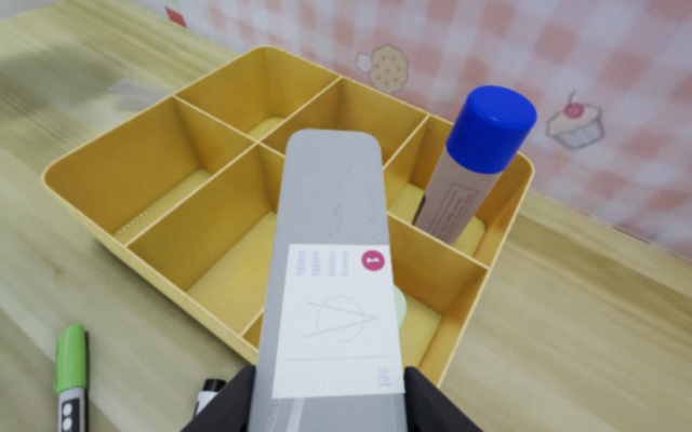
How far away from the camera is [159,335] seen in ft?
0.77

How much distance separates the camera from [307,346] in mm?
101

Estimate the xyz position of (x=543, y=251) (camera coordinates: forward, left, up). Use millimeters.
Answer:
(296, -173, -31)

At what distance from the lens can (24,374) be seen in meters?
0.21

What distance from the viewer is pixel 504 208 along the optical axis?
0.27 m

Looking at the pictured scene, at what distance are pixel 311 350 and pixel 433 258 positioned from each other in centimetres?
12.9

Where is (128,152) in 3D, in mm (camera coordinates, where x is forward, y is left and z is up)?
(253, 163, 47)

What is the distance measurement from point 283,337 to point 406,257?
13.9 cm

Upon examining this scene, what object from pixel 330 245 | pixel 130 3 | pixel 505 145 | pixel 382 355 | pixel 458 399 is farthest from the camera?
pixel 130 3

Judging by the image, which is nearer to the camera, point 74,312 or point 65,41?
point 74,312

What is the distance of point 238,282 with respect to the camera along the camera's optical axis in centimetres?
25.8

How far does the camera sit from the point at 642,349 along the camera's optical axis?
25.0 cm

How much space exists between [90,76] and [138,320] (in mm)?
331

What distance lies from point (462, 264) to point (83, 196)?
26.0 cm

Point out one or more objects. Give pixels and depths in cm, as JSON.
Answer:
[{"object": "clear ruler", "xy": [140, 89], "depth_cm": 39.0}, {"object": "grey pencil case", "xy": [330, 193], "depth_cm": 13.5}, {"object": "green capped white marker", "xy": [75, 402], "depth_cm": 19.7}, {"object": "blue capped glue stick", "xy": [456, 191], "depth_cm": 20.6}]

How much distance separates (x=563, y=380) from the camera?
0.766 feet

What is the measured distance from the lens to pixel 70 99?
0.38 meters

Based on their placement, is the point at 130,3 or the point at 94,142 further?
the point at 130,3
